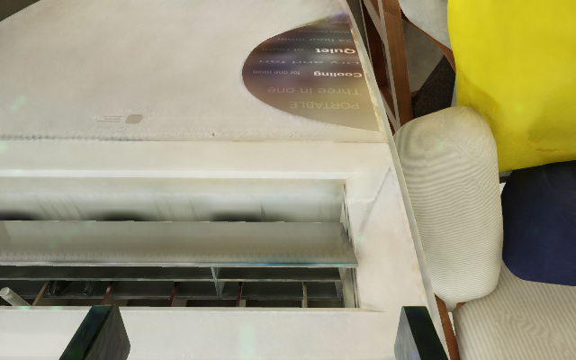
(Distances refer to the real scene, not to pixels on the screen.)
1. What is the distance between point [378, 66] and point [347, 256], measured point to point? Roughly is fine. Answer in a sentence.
The segment joining point [378, 66] and point [347, 256] has a length of 77 cm.
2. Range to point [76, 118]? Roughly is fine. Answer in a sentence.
The estimated depth of point [76, 118] from the camera is 30 cm.
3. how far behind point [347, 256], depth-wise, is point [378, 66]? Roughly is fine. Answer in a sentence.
The front-to-back separation from point [347, 256] back to point [378, 66] is 67 cm.
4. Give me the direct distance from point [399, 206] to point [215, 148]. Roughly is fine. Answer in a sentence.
The straight-line distance between point [399, 206] and point [215, 148] is 14 cm.
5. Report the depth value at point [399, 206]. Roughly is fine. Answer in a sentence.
Looking through the camera, point [399, 206] is about 24 cm away.
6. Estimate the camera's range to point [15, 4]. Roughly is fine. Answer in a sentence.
From where the picture was taken, point [15, 4] is about 79 cm away.
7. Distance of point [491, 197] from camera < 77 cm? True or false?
True
